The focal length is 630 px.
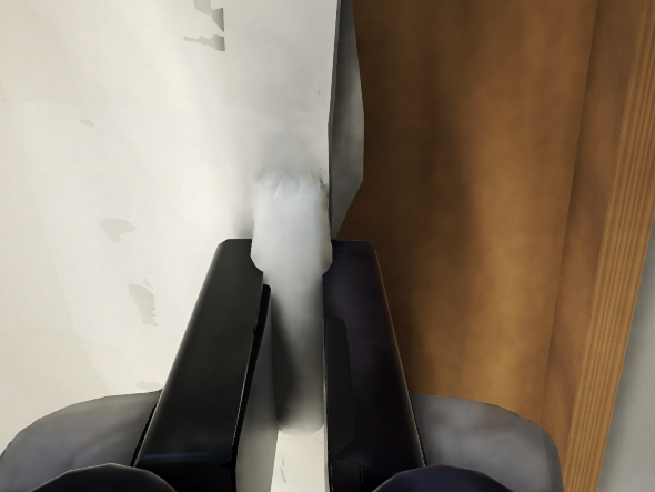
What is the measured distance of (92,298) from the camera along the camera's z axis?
100 mm

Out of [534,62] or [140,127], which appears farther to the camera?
[534,62]

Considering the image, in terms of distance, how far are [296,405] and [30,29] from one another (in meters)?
0.059

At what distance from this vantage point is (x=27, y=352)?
0.380 ft

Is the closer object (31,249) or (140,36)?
(140,36)

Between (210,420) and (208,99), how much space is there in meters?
0.040

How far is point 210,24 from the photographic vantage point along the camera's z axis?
0.227 feet

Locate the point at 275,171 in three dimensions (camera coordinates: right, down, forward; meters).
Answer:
(-0.006, -0.009, 0.072)

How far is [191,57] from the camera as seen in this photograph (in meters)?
0.072

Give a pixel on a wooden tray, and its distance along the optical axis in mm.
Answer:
[642, 114], 99 mm

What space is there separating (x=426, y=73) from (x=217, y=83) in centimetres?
5.3

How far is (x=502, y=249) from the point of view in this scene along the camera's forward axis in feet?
0.425

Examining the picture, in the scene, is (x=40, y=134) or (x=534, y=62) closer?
(x=40, y=134)

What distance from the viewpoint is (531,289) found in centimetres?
13.4

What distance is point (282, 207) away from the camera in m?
0.069

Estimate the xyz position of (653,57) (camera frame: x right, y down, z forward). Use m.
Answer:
(0.049, -0.028, 0.095)

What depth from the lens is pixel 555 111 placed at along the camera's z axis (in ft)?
0.382

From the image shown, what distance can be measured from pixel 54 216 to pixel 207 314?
0.049 metres
